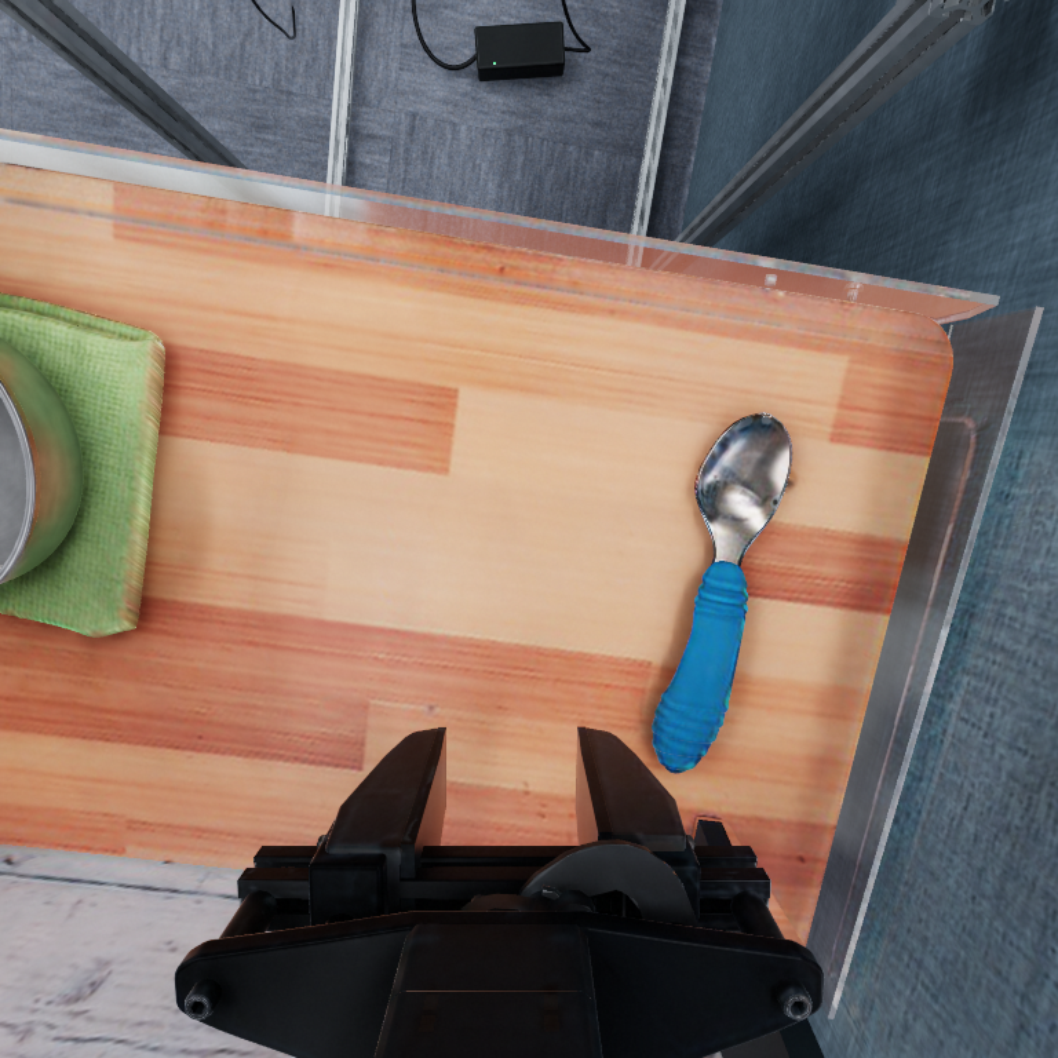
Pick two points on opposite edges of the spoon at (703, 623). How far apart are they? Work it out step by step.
Physical span ~ 13.7 cm
Opposite edges: (665, 768), (759, 413)
Span in the image = sqrt((759 - 665)**2 + (768 - 413)**2) = 367 px
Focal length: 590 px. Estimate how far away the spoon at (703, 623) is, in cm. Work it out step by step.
Depth = focal length * physical span / span in the image = 590 * 13.7 / 367 = 22.0 cm
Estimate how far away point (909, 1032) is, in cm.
24.7
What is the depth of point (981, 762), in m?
0.230
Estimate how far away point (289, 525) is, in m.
0.213
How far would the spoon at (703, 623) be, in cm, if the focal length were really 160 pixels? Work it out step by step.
Depth = focal length * physical span / span in the image = 160 * 13.7 / 367 = 6.0 cm
